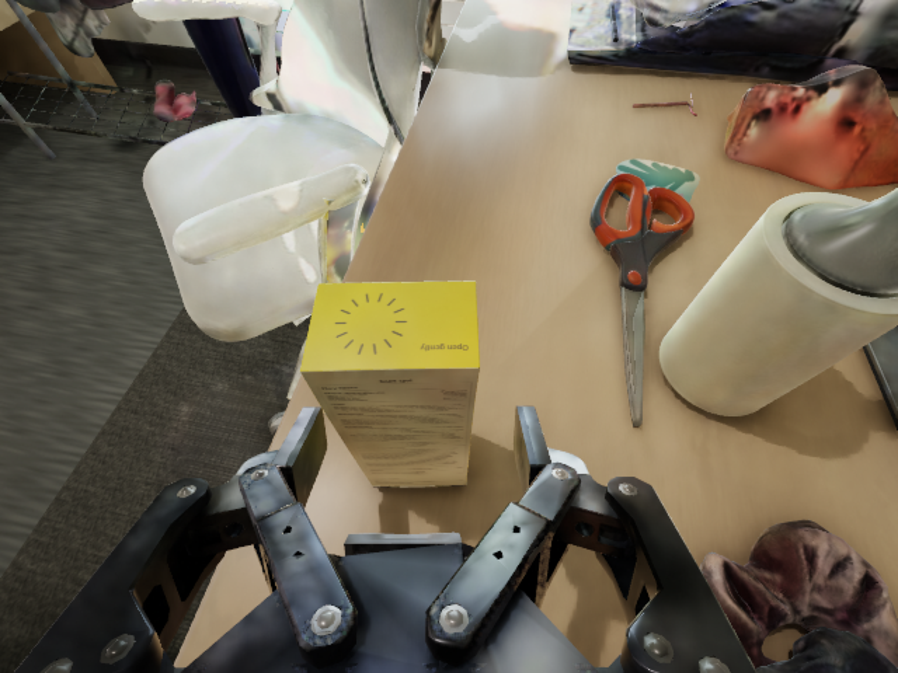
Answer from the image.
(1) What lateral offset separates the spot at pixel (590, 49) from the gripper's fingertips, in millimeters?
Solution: right 158
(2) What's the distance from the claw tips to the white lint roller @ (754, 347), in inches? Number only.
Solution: 6.0
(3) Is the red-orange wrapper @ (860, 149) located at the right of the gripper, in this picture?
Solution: Yes
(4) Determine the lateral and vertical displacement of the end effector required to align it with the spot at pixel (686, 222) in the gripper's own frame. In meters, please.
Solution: right 0.188 / up 0.057
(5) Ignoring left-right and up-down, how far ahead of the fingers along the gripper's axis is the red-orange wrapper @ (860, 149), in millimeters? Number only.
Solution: 220
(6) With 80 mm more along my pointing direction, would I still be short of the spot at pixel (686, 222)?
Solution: Yes
